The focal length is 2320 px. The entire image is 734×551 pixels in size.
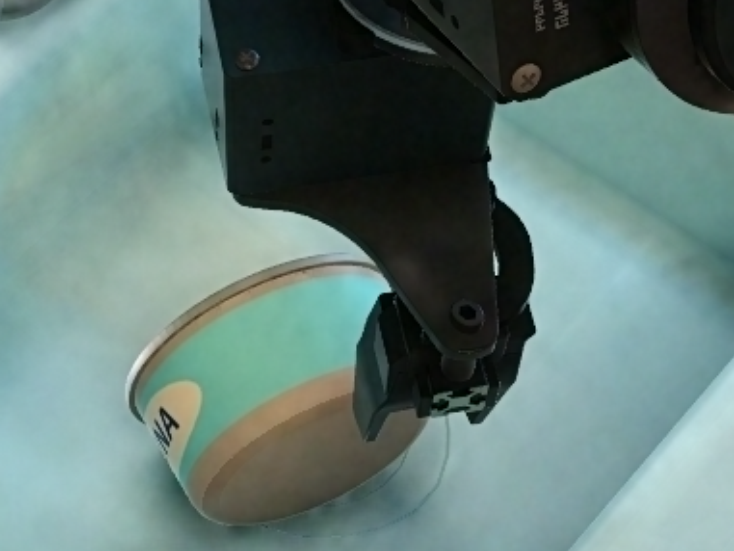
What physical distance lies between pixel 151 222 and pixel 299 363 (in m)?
0.104

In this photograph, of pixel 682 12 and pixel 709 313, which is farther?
pixel 709 313

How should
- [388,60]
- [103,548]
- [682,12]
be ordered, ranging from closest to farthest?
1. [682,12]
2. [388,60]
3. [103,548]

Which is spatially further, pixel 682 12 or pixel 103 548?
pixel 103 548

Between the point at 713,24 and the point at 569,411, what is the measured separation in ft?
0.972

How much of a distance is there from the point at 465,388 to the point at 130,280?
177mm

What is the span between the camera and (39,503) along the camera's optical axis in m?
0.531

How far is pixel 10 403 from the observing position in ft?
1.790

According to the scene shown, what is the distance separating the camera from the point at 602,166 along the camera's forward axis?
0.580m

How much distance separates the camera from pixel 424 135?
0.399 metres

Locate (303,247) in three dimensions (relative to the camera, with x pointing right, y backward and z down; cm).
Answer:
(-1.6, -57.6, -0.7)

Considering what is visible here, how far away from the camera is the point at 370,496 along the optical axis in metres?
0.538

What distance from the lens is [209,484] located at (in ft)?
1.622

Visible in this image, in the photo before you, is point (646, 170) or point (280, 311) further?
point (646, 170)

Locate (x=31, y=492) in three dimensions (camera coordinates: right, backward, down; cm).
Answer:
(-7.7, -53.2, 5.0)

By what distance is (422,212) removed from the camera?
1.327ft

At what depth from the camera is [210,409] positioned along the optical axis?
1.607ft

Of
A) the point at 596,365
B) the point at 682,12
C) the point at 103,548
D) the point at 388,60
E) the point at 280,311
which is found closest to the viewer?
the point at 682,12

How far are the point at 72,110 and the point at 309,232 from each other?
2.64 inches

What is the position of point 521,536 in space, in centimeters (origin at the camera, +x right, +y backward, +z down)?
(3.5, -53.3, 6.0)

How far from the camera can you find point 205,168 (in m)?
0.588

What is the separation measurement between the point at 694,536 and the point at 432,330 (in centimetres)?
10.5

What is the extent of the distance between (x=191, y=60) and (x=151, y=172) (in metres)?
0.030
